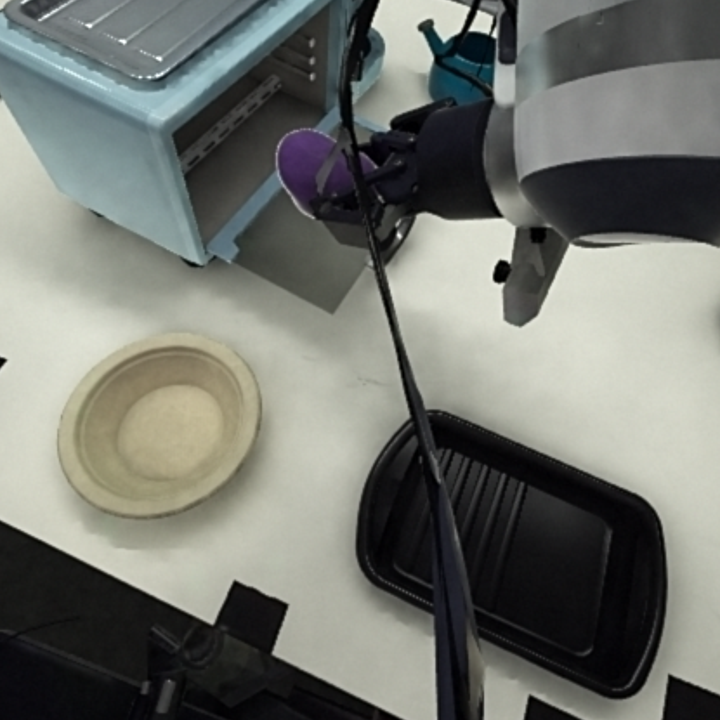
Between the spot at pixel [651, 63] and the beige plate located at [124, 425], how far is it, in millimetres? 465
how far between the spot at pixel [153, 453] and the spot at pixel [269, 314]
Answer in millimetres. 167
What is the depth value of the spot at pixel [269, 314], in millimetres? 533
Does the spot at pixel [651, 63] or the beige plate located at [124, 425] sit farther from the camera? beige plate located at [124, 425]
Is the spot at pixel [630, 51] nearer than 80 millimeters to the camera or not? No
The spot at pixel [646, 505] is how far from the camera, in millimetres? 442
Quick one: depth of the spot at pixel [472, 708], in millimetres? 154
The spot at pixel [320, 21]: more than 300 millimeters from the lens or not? Yes
